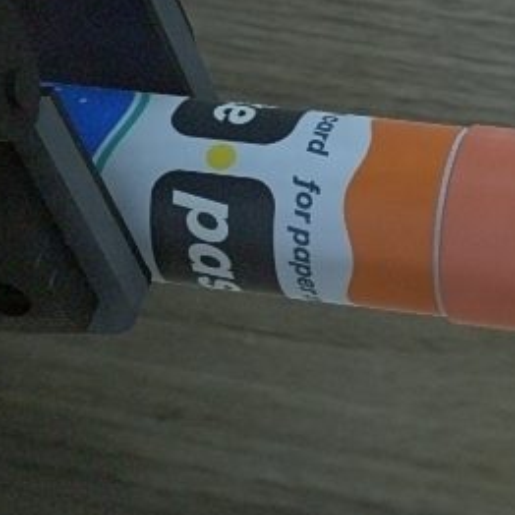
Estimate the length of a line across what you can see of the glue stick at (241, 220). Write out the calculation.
Real size ≈ 2.4 cm
Opposite edges: (234, 290), (254, 104)
Size in the image = √((254 - 234)² + (290 - 104)²) = 187 px
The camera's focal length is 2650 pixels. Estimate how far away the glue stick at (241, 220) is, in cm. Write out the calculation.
Distance = focal length × real size / size in the image = 2650 × 2.4 / 187 = 34.0 cm
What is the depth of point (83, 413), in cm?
40.6
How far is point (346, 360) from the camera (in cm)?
40.9
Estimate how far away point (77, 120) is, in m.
0.333
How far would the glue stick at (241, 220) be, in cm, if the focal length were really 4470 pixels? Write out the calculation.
Distance = focal length × real size / size in the image = 4470 × 2.4 / 187 = 57.4 cm
